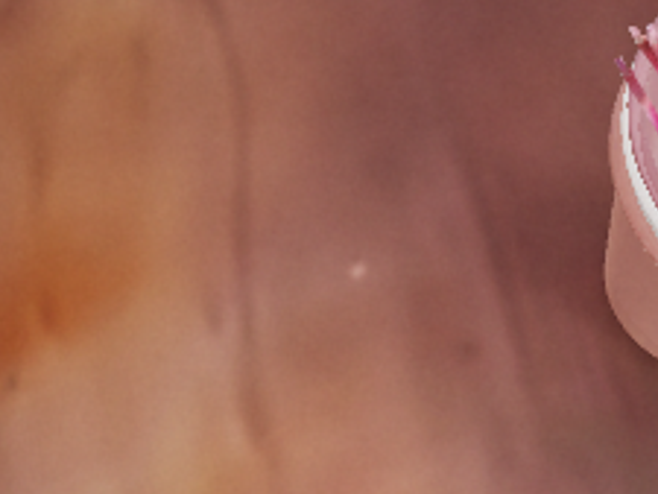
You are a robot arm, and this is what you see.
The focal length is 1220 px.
What distance is the point at (x=39, y=86) from the camera at?
[A] 18.3 cm [B] 28.7 cm [C] 7.4 cm [D] 11.7 cm
-> B
Work out how far the point at (x=589, y=27) is from the camera's viewpoint.
[A] 13.9 cm [B] 29.0 cm
-> B
Is the gap between the camera and the point at (x=331, y=112) smaller than 20 cm?
[A] Yes [B] No
-> B
does the camera sit more than 20 cm from the point at (x=486, y=135)
[A] Yes [B] No
-> A
